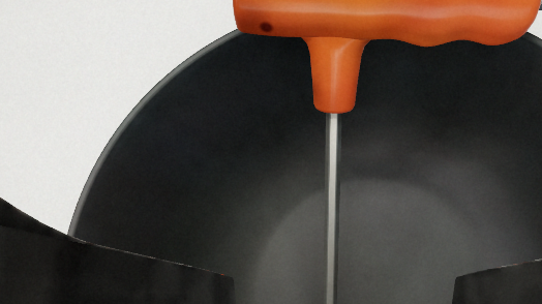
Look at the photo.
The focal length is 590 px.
[request] How far ahead of your fingertips is the spot at (360,87), counting only the way the gripper faces? Give it in m.
[reply] 0.102 m
[request] How should I move, left or right, to get my gripper in line with the spot at (253,12)?
[reply] left
[request] on the wrist cam picture how far up or down is the spot at (253,12) from where the fingers aim
Give it in m.
[reply] up by 0.039 m
[request] Is the spot at (525,38) left or right of the robot hand?
[reply] right
[request] how much do i slide the jaws over and up or down so they're lined up on the spot at (360,87)
Give it in m.
[reply] right by 0.008 m and up by 0.003 m
[request] How far forward until the jaws are level with the spot at (525,38)? Give it in m.
[reply] 0.066 m
